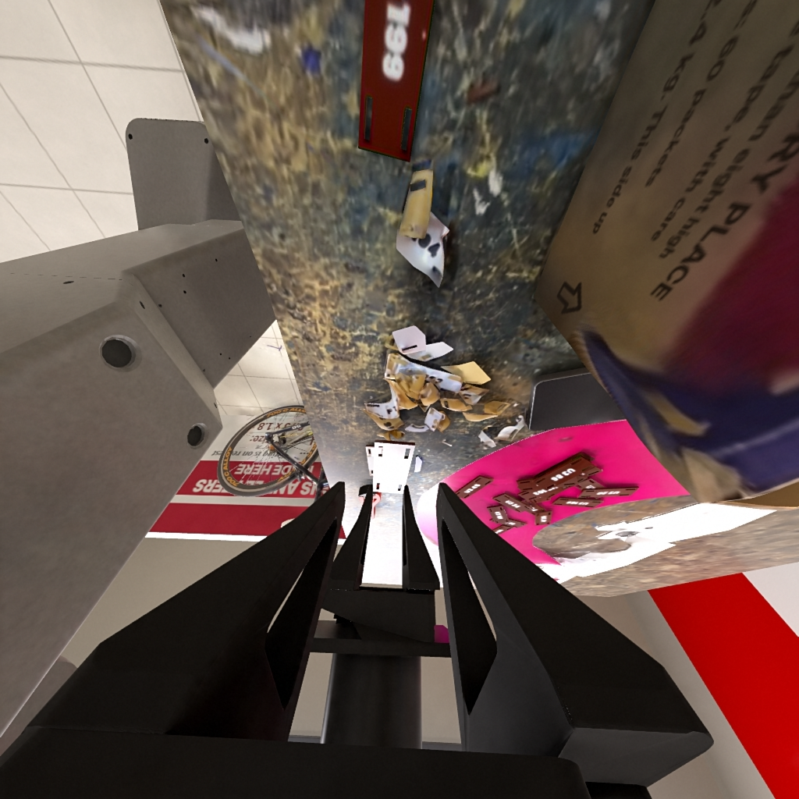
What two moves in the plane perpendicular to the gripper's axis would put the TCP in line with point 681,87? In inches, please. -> right by 4.1 in; up by 6.0 in
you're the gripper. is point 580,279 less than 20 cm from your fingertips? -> yes
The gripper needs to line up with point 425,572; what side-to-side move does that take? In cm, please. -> right by 2.1 cm
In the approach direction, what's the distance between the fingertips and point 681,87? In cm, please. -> 4.0 cm
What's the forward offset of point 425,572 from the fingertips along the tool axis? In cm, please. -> 1.5 cm
